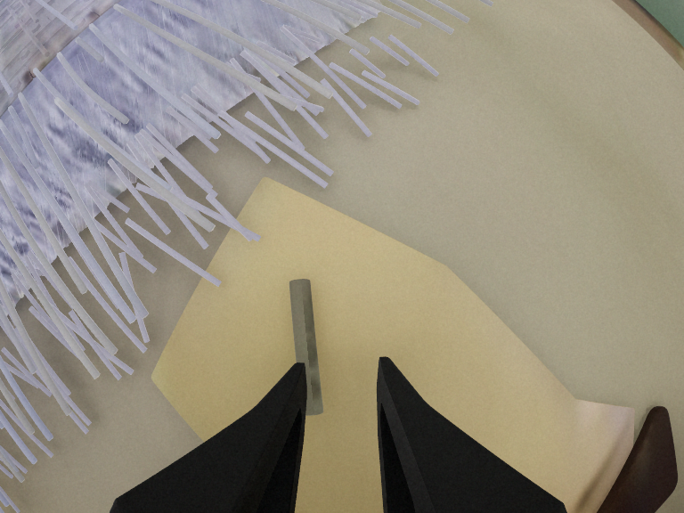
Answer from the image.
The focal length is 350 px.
the dark brown block located at (655, 461) depth value: 10.4 cm
the dark brown block located at (655, 461) ↔ the grey rod located at (309, 356) distance: 18.0 cm
nearest pick (the spot at (413, 446), the grey rod located at (309, 356)): The spot at (413, 446)
